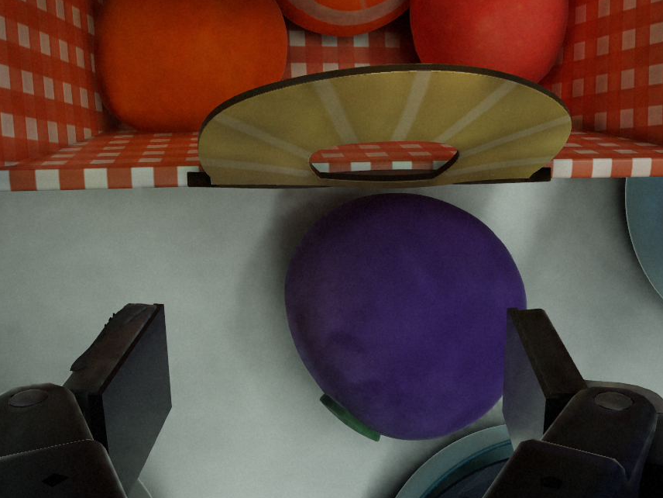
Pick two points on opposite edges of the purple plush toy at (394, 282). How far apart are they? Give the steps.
Actual size: about 7.6 cm
Opposite edges: (356, 198), (462, 428)
Size in pixels = sqrt((462 - 356)^2 + (428 - 198)^2) = 253 px
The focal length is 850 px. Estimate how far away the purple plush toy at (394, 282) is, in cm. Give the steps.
Distance from the camera = focal length * actual size / size in pixels = 850 * 7.6 / 253 = 25.5 cm
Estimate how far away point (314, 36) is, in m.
0.274
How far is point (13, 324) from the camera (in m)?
0.281
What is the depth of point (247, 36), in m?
0.236
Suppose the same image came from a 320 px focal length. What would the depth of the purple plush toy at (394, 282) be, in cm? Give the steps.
Distance from the camera = focal length * actual size / size in pixels = 320 * 7.6 / 253 = 9.6 cm
